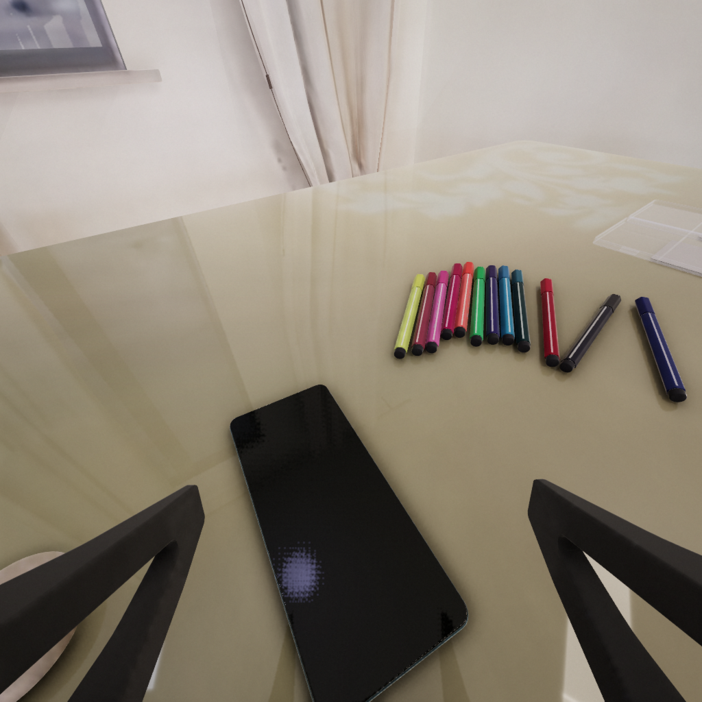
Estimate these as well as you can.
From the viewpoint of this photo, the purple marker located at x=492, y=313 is 30.8 centimetres away.
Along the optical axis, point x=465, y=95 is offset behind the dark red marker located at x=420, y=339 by 97.4 centimetres.
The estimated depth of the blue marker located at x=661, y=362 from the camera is 25.8 centimetres.
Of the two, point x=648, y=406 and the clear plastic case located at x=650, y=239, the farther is the clear plastic case located at x=650, y=239.
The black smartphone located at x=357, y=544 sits 17.0 centimetres from the camera.
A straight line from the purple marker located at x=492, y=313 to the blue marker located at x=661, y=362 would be 12.9 centimetres long.
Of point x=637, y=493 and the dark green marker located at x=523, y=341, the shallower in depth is point x=637, y=493.
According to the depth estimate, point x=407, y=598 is 15.3 centimetres from the camera.
